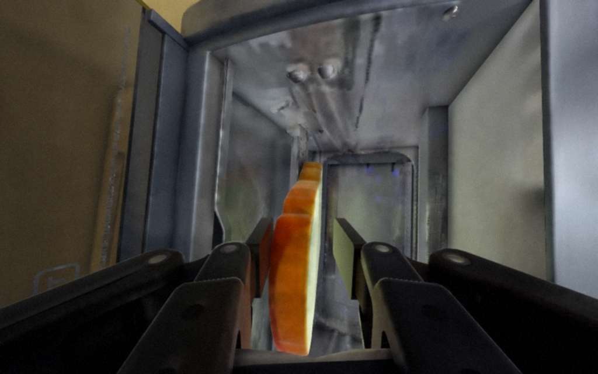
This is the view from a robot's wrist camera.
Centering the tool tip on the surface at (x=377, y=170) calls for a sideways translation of 12 centimetres right.
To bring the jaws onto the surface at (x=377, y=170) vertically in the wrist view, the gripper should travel 3 centimetres up.
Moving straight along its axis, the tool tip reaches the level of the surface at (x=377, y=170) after 17 centimetres.
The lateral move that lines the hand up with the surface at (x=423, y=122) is 11 centimetres right.
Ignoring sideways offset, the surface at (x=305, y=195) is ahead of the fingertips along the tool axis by 2 centimetres.
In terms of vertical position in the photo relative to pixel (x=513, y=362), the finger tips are further up.
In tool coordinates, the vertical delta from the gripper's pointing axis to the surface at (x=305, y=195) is 2 centimetres up.
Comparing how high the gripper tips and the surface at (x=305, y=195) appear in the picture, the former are lower.
